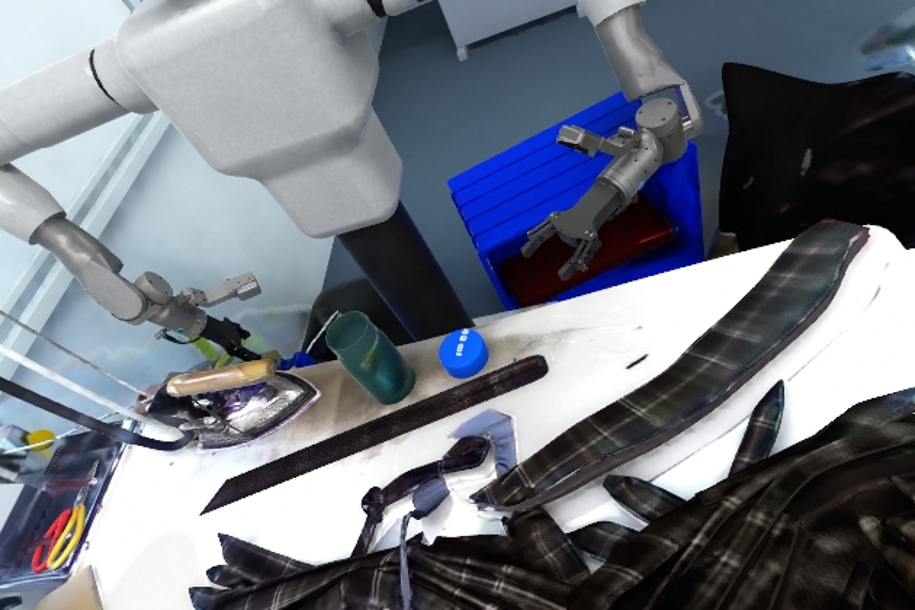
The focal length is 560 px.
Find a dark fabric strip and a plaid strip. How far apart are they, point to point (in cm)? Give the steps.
Dark fabric strip: at (421, 414), depth ≈ 82.3 cm
Plaid strip: at (819, 257), depth ≈ 70.8 cm
Gap in the image plane ≈ 56.0 cm
Depth gap = 82.3 - 70.8 = 11.5 cm
Distance = √(gap in the image plane² + depth gap²) = √(56.0² + 11.5²) = 57.2 cm
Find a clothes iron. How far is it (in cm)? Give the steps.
Location: (238, 398)
Edges: (152, 417), (319, 395)
Apparent size = √((319 - 152)² + (417 - 395)²) = 168 px
Real size ≈ 27.2 cm
Distance = focal length × real size / apparent size = 560 × 27.2 / 168 = 90.7 cm
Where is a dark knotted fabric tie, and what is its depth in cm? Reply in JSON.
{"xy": [475, 450], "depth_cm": 73.8}
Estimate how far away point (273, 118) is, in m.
0.716
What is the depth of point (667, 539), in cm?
52.8
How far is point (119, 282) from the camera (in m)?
0.885
